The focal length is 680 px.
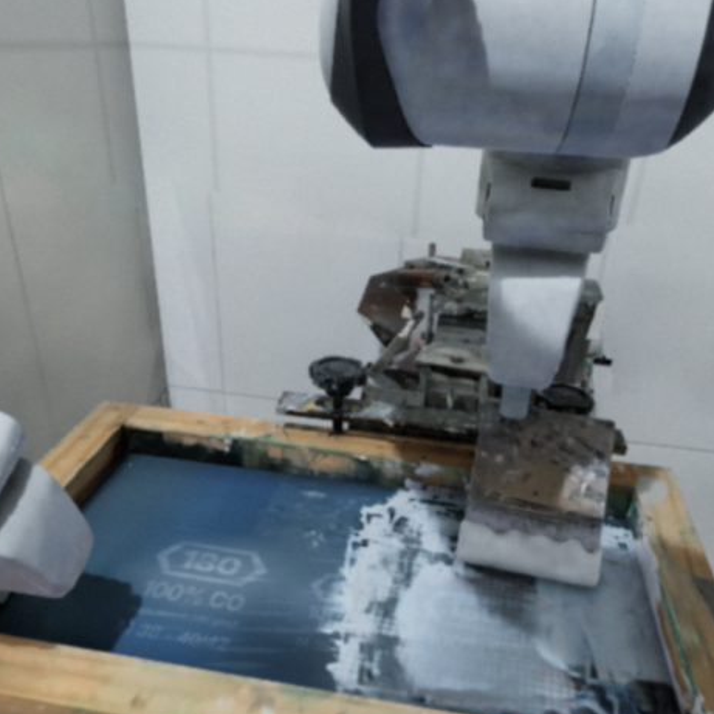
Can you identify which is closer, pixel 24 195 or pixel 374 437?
pixel 374 437

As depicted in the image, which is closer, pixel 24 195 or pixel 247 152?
pixel 24 195

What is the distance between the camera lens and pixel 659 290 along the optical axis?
1.091 meters

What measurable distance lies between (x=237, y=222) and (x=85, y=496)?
0.725 m

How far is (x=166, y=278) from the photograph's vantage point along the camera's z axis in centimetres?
123.8

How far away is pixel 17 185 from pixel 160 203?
0.341 meters

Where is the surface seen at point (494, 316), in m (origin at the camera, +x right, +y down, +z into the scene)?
(0.074, -0.021, 0.368)

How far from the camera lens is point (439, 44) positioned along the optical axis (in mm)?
280

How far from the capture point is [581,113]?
29.4 centimetres

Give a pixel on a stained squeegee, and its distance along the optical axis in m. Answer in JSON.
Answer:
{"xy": [536, 456], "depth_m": 0.487}

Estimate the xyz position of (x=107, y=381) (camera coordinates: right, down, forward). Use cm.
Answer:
(-39.5, 4.2, 110.2)

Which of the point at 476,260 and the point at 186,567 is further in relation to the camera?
the point at 476,260

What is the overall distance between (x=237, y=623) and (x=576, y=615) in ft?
0.727

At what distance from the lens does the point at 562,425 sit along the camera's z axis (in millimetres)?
492

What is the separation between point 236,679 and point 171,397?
1037 millimetres

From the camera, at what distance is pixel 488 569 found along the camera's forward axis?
1.551 ft

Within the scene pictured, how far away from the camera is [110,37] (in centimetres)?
103.7

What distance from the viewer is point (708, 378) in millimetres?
1133
